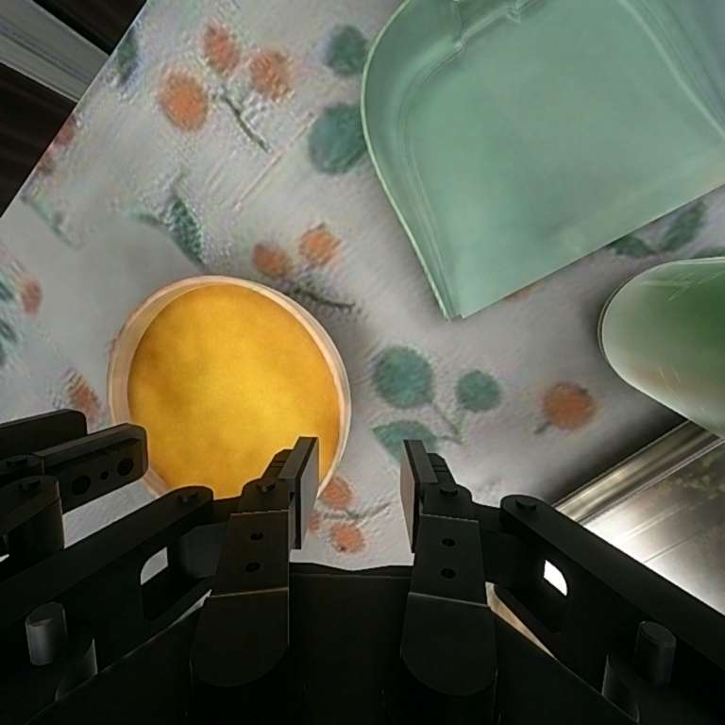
How far should you strafe to line up with the point at column 571, row 380, in metres? right: 0.102 m
As seen by the hand camera, should the hand move up or down to line up on the point at column 202, row 292? up
Gripper needs to go left or right to reach the point at column 173, row 203? left
In the camera on the hand, the point at column 571, row 380 is how much up or down from the gripper center line, in metres? up: 0.019 m
